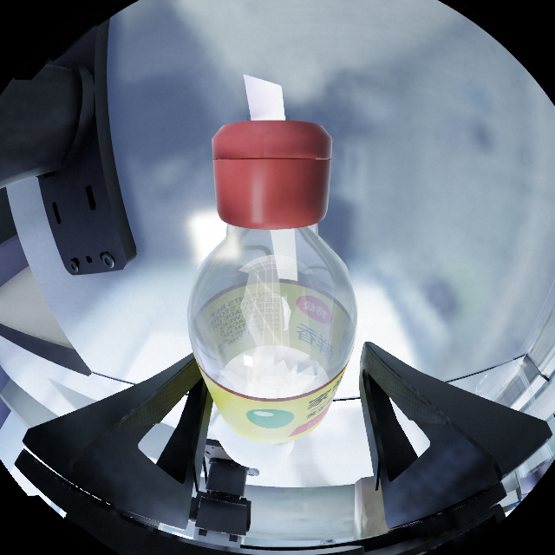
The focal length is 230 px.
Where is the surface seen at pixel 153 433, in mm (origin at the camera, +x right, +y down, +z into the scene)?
(-380, 475, 511)

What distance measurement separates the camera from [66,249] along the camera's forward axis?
0.341 feet

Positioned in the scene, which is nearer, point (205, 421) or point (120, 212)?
point (205, 421)

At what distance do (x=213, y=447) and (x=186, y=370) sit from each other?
0.892 feet

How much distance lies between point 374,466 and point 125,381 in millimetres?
248

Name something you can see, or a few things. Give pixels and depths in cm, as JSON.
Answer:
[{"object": "white fork", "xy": [270, 105], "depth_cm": 7.3}, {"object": "bottle", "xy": [279, 359], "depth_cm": 5.1}]

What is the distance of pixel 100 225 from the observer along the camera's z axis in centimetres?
9.5

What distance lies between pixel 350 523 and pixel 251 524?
26.0 cm

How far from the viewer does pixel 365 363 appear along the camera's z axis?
83 mm

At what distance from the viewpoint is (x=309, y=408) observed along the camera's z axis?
2.61 inches

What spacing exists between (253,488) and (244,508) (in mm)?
367

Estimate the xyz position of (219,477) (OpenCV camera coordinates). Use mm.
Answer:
(-87, 301, 243)

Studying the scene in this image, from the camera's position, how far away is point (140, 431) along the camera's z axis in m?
0.04

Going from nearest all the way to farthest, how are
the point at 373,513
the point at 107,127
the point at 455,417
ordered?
the point at 455,417 < the point at 107,127 < the point at 373,513

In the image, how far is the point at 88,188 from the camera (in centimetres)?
8.7

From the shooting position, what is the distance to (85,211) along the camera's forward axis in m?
0.09

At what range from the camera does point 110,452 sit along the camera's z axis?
30 mm

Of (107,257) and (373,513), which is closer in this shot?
(107,257)
